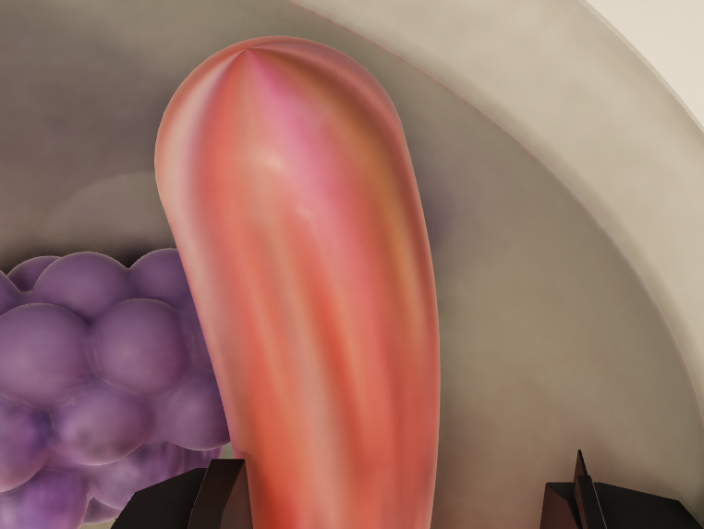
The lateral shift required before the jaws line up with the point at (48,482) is 1.8 inches left.
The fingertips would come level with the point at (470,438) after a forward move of 1.2 inches.
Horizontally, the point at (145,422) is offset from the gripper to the left.
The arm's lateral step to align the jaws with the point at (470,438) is 0.5 inches right.
